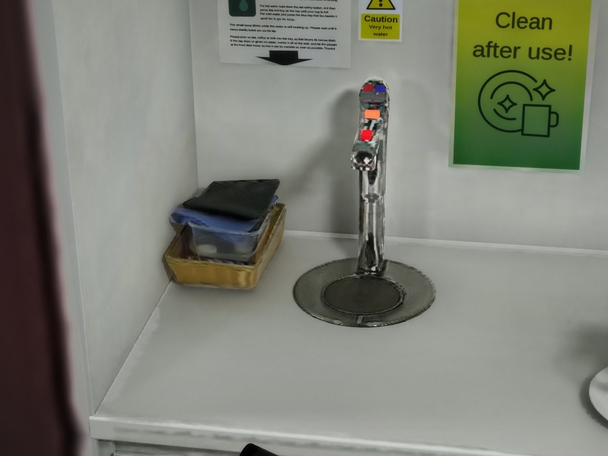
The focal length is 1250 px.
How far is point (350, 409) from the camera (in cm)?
163.6
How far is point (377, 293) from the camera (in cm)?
190.6
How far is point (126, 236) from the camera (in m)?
1.724
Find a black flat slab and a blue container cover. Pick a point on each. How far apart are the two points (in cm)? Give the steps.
Black flat slab: at (248, 193), depth ≈ 198.6 cm
Blue container cover: at (194, 217), depth ≈ 192.7 cm
Offset in the image plane ≈ 8.9 cm
Depth offset = 198.6 - 192.7 = 5.9 cm
Total distance = √(offset in the image plane² + depth offset²) = √(8.9² + 5.9²) = 10.7 cm
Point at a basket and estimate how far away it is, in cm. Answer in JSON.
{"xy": [184, 252], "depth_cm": 198.2}
